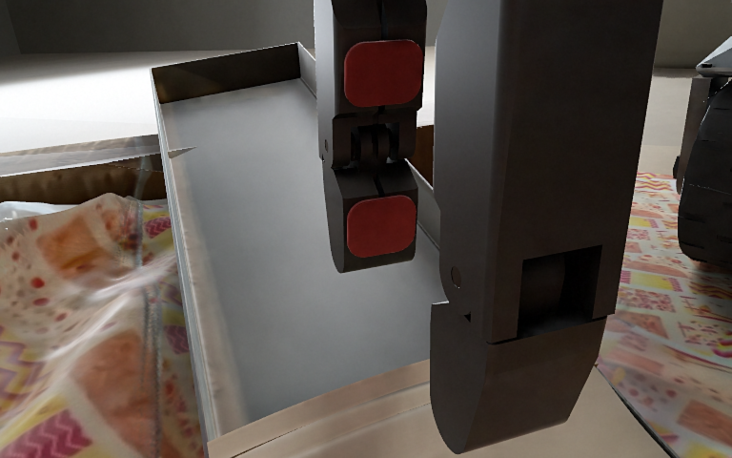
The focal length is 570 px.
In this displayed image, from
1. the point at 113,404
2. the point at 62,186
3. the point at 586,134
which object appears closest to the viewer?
the point at 586,134

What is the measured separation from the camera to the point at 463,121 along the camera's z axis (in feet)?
0.460

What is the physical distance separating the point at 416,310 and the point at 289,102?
0.411 meters

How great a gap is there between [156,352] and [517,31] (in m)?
0.308

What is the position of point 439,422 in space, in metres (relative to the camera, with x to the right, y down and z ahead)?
(0.024, 0.064, 0.190)

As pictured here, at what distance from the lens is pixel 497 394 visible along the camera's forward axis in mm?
161

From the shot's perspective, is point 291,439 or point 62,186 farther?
point 62,186

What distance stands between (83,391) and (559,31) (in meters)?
0.318

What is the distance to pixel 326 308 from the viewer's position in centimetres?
38.5

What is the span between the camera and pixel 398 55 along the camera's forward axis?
0.239m

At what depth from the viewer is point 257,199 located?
0.514 m

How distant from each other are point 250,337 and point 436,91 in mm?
255

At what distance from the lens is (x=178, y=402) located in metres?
0.329

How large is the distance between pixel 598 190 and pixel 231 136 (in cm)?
54.4

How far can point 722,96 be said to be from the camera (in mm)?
391

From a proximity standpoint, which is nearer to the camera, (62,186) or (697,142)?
(697,142)

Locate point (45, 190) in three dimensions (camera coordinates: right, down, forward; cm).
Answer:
(-31.4, -3.8, 56.2)

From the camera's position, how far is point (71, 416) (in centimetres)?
31.2

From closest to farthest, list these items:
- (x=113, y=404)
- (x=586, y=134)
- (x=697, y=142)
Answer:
1. (x=586, y=134)
2. (x=113, y=404)
3. (x=697, y=142)

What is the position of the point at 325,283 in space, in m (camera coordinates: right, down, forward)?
(-0.029, 0.039, 0.408)

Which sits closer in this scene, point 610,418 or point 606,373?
point 610,418

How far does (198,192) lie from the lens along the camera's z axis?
533mm

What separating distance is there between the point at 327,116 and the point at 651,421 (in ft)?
0.771
